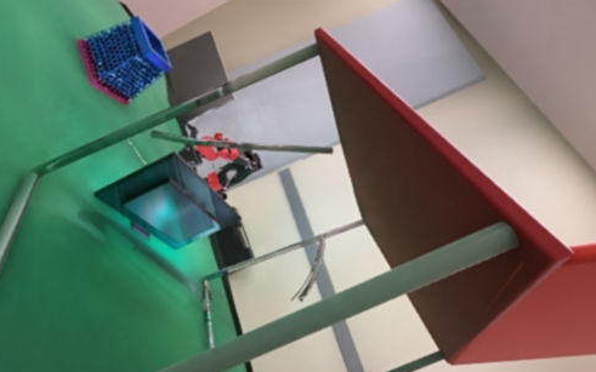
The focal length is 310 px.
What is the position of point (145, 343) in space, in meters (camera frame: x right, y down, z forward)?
(-0.257, 0.265, 0.495)

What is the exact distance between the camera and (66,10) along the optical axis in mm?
794

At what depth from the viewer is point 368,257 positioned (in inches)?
76.40

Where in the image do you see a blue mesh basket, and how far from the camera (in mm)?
[118, 53], 741 mm

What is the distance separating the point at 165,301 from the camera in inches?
23.85

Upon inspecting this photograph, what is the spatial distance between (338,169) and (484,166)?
907 millimetres

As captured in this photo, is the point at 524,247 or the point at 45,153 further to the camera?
the point at 45,153

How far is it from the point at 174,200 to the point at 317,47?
38.6 cm

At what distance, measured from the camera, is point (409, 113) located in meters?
0.25

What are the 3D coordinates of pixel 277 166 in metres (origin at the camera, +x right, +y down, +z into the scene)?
(-0.156, -0.137, 2.288)

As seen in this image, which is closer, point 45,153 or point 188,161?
point 45,153

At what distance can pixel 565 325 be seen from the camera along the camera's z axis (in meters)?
0.30

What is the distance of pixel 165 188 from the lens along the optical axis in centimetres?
56.8

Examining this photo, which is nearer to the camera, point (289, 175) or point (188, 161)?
point (188, 161)

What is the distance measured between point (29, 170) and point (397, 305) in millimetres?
1833

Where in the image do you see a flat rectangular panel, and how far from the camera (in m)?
[183,205], 0.614 m

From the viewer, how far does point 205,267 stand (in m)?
0.86

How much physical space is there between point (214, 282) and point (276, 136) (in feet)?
5.42

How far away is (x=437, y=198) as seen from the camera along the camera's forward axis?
0.820 ft
